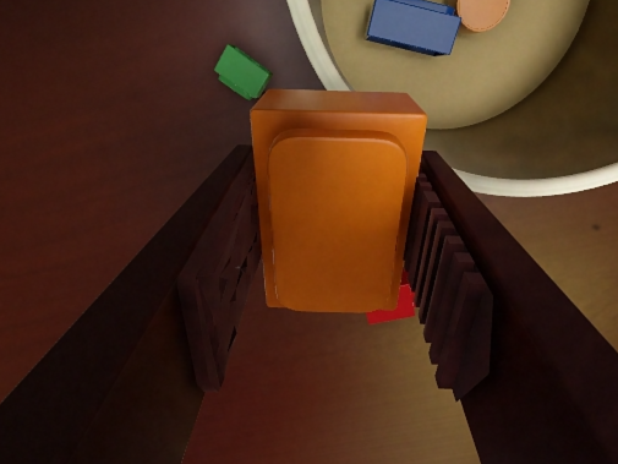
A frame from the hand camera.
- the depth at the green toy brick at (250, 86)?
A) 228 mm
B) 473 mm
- A) 228 mm
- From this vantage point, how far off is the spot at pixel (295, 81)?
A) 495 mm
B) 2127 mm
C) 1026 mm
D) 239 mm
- D) 239 mm
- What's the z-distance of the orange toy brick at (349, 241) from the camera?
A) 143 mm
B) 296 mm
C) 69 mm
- C) 69 mm
